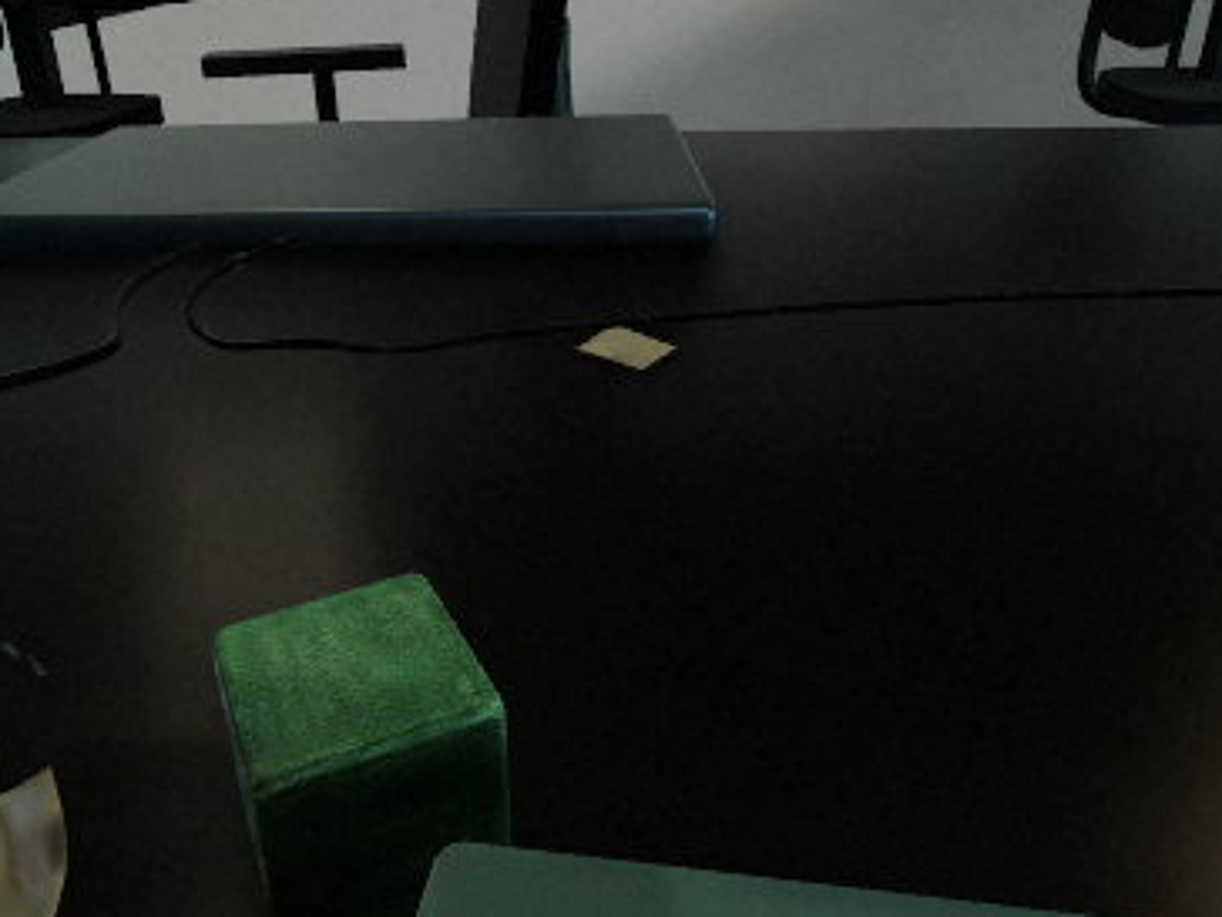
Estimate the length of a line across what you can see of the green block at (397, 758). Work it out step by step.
Actual size ≈ 2.9 cm
Endpoints: (242, 797), (506, 731)
Apparent size = sqrt((506 - 242)^2 + (797 - 731)^2) = 272 px
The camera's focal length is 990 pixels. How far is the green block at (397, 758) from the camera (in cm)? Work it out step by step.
Distance from the camera = focal length * actual size / apparent size = 990 * 2.9 / 272 = 10.6 cm
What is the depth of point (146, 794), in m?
0.14
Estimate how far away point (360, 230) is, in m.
0.35
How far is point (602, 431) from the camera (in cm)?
23.2
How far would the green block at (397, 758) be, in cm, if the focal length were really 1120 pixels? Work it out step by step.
Distance from the camera = focal length * actual size / apparent size = 1120 * 2.9 / 272 = 11.9 cm
